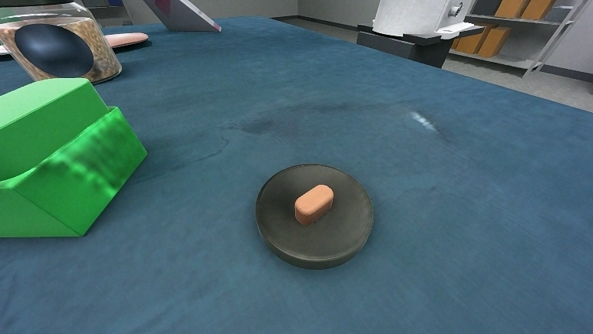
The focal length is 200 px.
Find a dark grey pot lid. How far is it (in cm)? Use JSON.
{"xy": [288, 207], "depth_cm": 10.5}
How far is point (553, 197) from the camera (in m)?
0.113
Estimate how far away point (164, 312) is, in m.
0.075
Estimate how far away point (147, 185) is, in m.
0.121
